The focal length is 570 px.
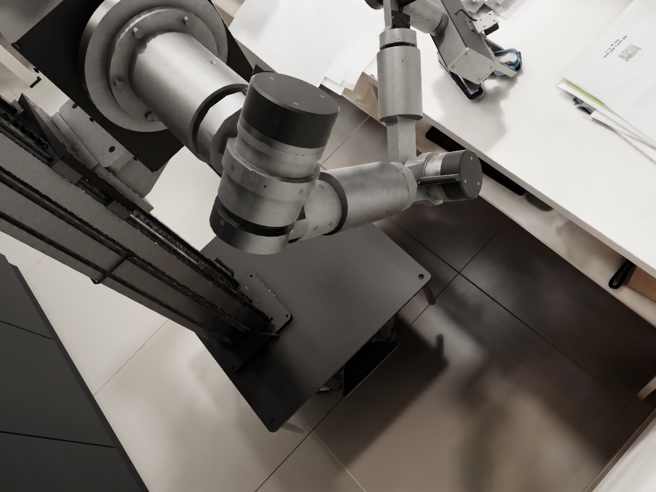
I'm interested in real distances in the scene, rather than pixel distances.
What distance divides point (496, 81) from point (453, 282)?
719 millimetres

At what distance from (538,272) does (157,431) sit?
1.193m

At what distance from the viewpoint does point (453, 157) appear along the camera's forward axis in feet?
2.288

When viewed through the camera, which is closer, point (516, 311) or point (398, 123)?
point (398, 123)

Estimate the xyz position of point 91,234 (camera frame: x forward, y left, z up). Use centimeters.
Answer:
(85.5, 35.7, 1.7)

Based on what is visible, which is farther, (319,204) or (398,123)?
(398,123)

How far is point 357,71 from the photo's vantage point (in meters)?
1.104

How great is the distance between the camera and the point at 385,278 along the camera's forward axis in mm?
1304

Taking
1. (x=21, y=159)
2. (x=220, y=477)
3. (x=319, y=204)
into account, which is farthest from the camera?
(x=220, y=477)

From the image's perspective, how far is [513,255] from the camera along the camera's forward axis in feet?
5.191

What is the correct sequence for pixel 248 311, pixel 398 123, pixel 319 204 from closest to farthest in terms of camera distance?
pixel 319 204, pixel 398 123, pixel 248 311

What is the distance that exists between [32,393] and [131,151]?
3.618ft

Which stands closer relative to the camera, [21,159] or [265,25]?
[21,159]

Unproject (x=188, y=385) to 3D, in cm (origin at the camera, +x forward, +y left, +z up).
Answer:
(171.8, 42.5, -42.3)

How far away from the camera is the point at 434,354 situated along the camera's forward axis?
1537 mm

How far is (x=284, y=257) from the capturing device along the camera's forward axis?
4.615 feet

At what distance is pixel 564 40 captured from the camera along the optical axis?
3.268 ft

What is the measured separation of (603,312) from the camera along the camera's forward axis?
4.771ft

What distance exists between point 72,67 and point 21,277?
1.778 metres

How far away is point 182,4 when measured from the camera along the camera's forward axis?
54.6 cm

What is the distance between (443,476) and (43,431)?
994 mm

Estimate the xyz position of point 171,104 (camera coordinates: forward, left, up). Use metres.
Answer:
(0.498, 0.138, 0.125)

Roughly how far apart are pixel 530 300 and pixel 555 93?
27.90 inches
